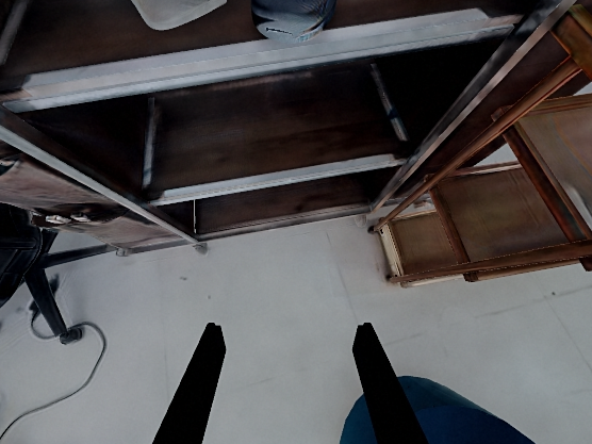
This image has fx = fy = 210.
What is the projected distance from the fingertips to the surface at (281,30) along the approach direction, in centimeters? 27.7 centimetres.
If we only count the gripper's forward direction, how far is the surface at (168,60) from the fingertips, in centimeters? 27.0 centimetres.
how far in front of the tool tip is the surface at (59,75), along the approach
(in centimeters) 25.8 centimetres.
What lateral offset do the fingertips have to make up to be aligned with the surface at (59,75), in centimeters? Left by 29.6 centimetres.
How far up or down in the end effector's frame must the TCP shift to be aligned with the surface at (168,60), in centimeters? Up by 17.2 centimetres.
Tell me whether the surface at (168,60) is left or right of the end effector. Left.
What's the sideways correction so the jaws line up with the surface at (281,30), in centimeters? Left by 0.8 centimetres.
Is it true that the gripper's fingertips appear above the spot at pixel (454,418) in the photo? Yes.
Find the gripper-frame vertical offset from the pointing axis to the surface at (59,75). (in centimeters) Up by 15.4 centimetres.
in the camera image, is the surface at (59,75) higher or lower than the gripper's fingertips Higher.
